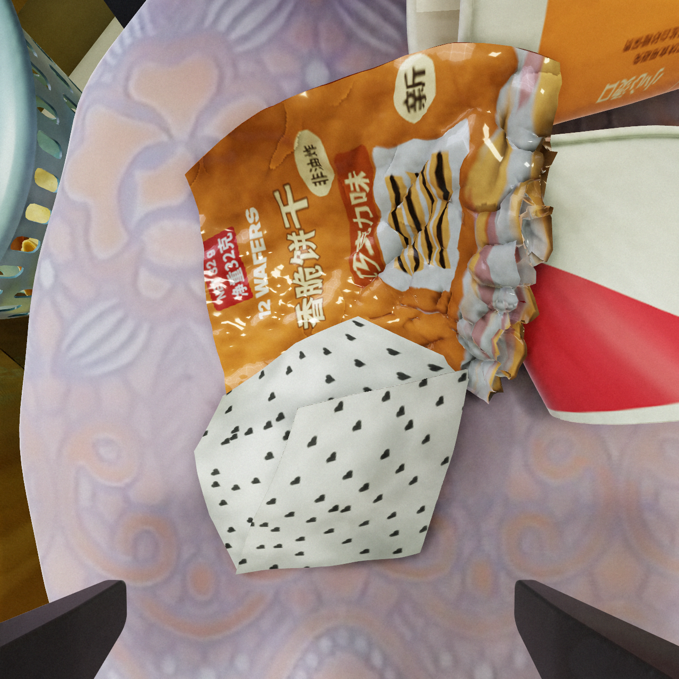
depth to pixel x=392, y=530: 112 mm
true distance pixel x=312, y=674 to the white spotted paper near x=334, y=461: 94 mm
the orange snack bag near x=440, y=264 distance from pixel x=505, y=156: 30 mm
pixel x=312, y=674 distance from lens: 123 mm
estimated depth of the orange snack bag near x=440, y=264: 94 mm
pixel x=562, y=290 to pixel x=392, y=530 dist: 91 mm
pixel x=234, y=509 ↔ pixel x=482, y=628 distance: 102 mm
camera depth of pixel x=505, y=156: 72 mm
